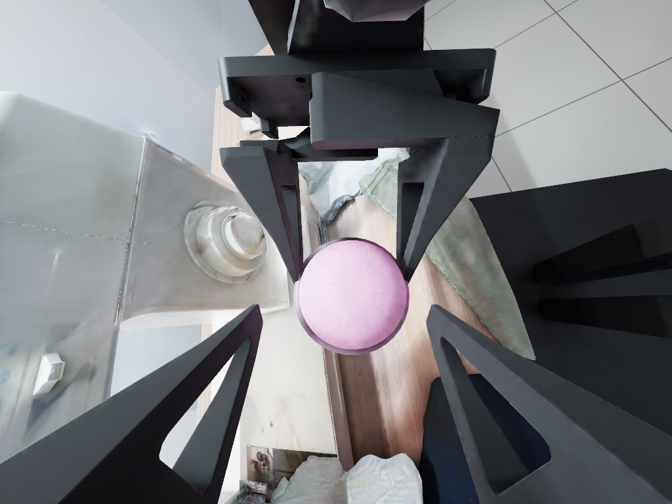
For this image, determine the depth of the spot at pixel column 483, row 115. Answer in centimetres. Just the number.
7.8

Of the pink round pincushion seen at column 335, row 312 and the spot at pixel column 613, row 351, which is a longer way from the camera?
spot at pixel column 613, row 351

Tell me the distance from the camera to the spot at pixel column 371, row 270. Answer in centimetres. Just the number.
10.1

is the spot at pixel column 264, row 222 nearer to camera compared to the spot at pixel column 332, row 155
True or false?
true

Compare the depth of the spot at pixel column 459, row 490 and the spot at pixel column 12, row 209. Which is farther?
spot at pixel column 459, row 490

